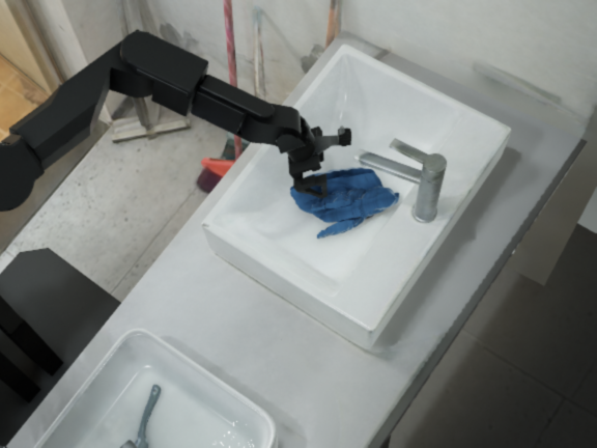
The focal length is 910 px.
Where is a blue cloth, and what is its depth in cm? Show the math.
Position in the image: (353, 193)
Edges: (310, 213), (377, 175)
Apparent size = √((377 - 310)² + (213 - 175)²) = 77 px
Real size ≈ 16.6 cm
Depth = focal length × real size / apparent size = 910 × 16.6 / 77 = 196.2 cm
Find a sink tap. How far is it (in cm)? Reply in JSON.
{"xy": [425, 206], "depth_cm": 175.5}
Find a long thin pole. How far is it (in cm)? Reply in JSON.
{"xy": [255, 68], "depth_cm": 258.6}
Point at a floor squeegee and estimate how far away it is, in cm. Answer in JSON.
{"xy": [141, 104], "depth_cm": 297.2}
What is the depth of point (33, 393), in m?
2.487
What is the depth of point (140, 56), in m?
1.730
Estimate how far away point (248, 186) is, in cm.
192.9
